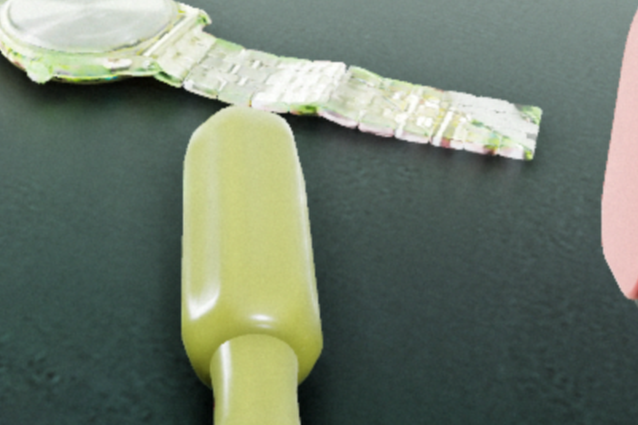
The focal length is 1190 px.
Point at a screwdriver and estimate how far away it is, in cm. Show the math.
Pixel: (269, 287)
Opposite edges: (194, 370), (319, 356)
Size in pixels = √((319 - 194)² + (370 - 356)²) = 126 px
Actual size ≈ 1.9 cm
Distance from the camera = focal length · actual size / size in pixels = 1190 · 1.9 / 126 = 17.9 cm
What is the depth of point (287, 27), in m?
0.29
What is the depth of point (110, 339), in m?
0.20
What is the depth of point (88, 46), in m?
0.26
